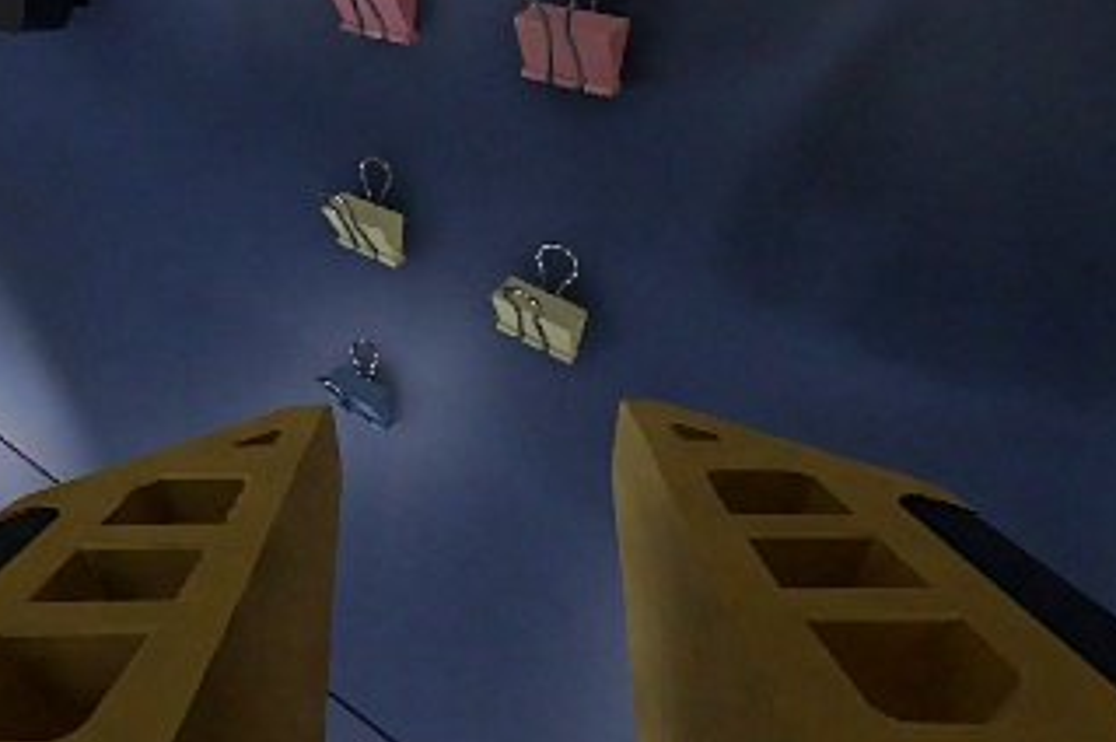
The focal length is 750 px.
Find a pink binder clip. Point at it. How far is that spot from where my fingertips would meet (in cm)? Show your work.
Where the fingertips would meet: at (476, 428), depth ≈ 9.8 cm
Pink binder clip: at (561, 57), depth ≈ 10.4 cm
Forward = object depth − fingertip depth = 10.4 − 9.8 = 0.6 cm
Right of the fingertips ≈ 1.2 cm
Down from the fingertips ≈ -5.0 cm
Straight-line distance = √(forward² + right² + down²) = √(0.6² + 1.2² + (-5.0)²) = 5.2 cm
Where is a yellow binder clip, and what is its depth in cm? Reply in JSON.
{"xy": [365, 222], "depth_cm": 13.4}
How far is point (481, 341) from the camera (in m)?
0.138
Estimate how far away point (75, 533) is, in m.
0.063
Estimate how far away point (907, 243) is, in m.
0.092
